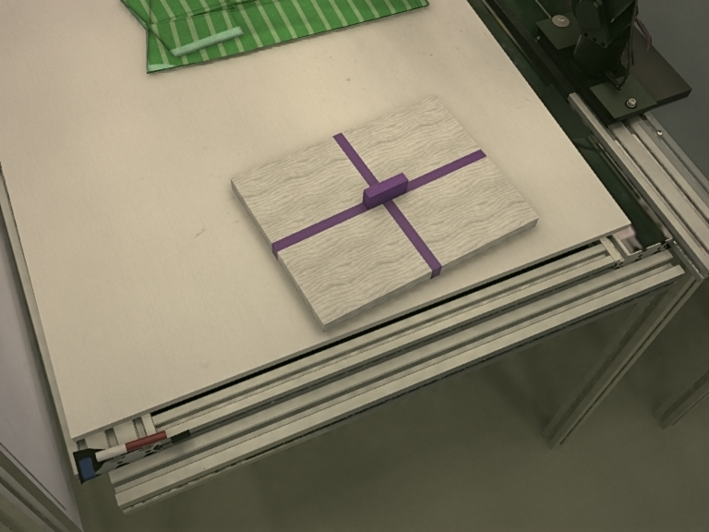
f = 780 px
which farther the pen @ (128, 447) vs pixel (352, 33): pixel (352, 33)
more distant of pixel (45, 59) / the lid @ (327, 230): pixel (45, 59)
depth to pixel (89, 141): 101.1 cm
